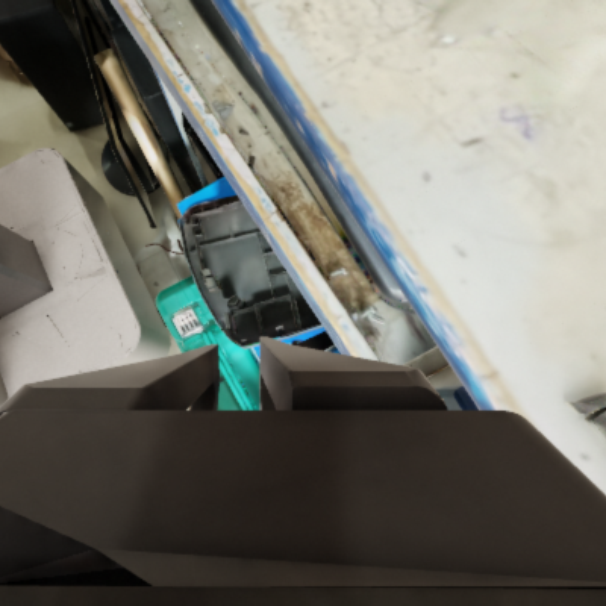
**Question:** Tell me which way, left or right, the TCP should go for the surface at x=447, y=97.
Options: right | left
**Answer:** right

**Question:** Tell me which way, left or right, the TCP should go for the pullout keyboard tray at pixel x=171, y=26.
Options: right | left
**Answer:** left

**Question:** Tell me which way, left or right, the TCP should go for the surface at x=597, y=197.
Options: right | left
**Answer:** right

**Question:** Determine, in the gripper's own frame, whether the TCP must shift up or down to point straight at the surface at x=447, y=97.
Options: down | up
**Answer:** up

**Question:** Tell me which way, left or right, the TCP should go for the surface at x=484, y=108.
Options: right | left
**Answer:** right

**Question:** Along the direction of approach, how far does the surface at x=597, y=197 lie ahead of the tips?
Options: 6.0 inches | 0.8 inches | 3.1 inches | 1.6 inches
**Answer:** 0.8 inches

